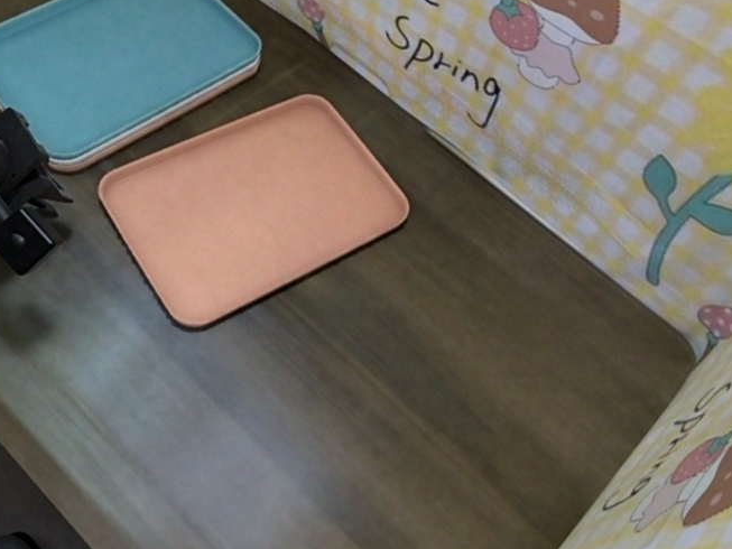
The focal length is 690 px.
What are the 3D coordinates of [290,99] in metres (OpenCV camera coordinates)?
(-0.100, -0.218, 0.855)

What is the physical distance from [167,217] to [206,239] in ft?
0.17

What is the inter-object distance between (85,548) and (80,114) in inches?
33.41

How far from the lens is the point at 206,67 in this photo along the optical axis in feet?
2.78

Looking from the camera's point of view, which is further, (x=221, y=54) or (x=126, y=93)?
(x=221, y=54)

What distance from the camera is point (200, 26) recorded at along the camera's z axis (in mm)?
880

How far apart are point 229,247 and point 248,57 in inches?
10.61

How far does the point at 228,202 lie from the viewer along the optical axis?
0.78 m

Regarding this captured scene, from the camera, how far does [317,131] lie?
2.813 ft

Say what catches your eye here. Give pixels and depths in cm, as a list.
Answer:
- white tray [150, 120]: 79.0 cm
- teal tray [120, 57]: 83.1 cm
- orange tray [267, 166]: 81.7 cm

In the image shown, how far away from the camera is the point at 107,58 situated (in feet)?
2.71

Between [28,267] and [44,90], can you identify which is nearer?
[28,267]

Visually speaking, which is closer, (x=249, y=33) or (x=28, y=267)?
(x=28, y=267)

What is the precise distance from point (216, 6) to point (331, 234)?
0.36 meters

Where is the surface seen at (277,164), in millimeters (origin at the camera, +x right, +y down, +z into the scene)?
(-112, -132, 821)

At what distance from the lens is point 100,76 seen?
81.1 cm

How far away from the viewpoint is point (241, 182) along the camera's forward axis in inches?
31.45

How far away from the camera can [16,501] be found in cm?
125.4
